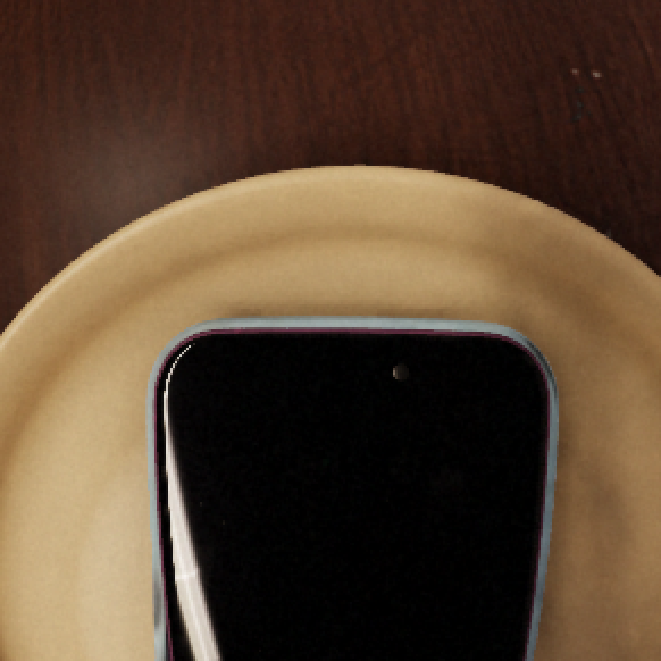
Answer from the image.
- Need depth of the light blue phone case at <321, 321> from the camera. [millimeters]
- From the viewpoint of this photo, the light blue phone case at <321, 321> is 93 mm away.
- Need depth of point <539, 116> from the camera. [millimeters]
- From the viewpoint of this photo, point <539, 116> is 116 mm away.
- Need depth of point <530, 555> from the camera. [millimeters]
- From the viewpoint of this photo, point <530, 555> is 85 mm away.
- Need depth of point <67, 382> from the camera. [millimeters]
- From the viewpoint of this photo, point <67, 382> is 103 mm away.
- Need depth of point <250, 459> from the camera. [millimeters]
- From the viewpoint of this photo, point <250, 459> is 89 mm away.
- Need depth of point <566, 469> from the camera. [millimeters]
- From the viewpoint of this photo, point <566, 469> is 103 mm away.
